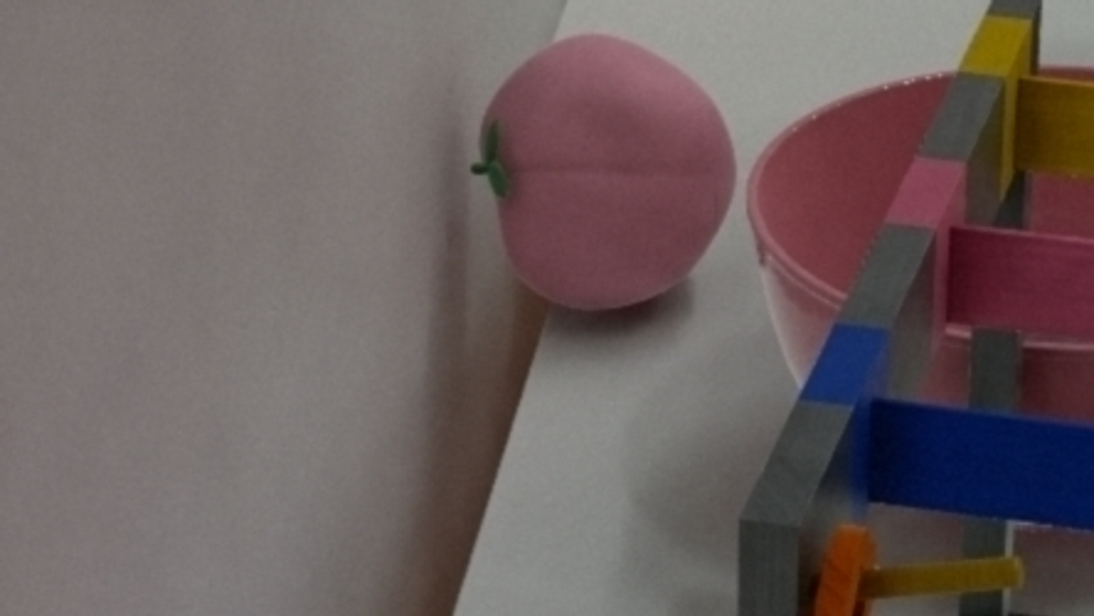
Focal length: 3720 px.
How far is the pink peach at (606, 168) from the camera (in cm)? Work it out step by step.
Physical span: about 6.9 cm
Edges: (554, 42), (659, 293)
Span in pixels = sqrt((659 - 554)^2 + (293 - 42)^2) = 272 px
Depth = focal length * physical span / span in pixels = 3720 * 6.9 / 272 = 94.4 cm
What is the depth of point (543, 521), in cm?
89.0
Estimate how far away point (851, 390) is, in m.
0.622
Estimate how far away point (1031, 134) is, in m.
0.746
